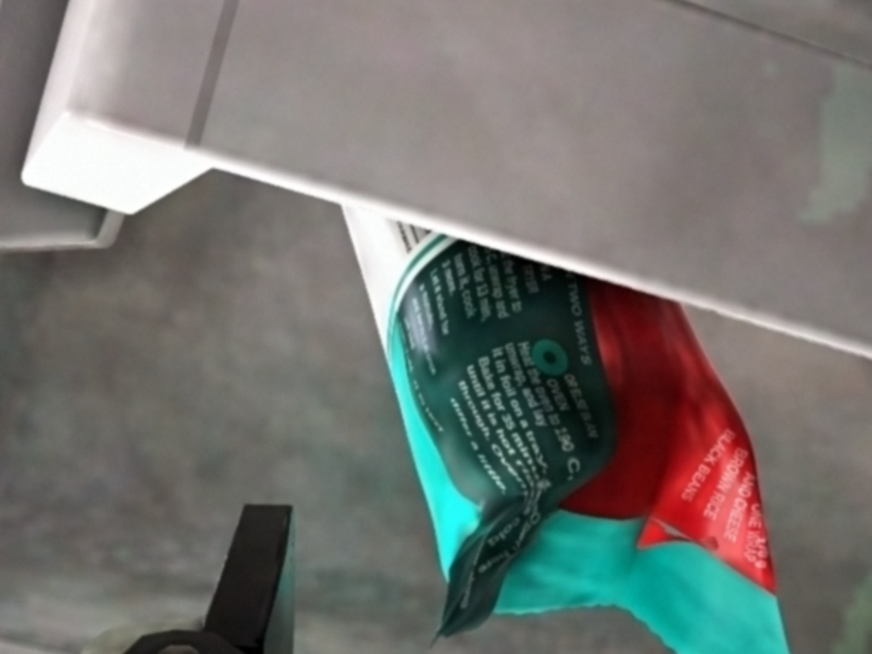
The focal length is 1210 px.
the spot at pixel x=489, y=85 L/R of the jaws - left
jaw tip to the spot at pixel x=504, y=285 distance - 4.8 centimeters
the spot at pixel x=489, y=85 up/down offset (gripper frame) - 6.1 centimeters up
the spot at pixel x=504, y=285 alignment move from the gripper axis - 1.2 centimeters to the left, 2.8 centimeters up
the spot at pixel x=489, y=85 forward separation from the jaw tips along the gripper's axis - 2.8 centimeters
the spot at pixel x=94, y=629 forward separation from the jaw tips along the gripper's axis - 6.7 centimeters
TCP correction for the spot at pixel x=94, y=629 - 9.0 centimeters to the left, 5.0 centimeters down
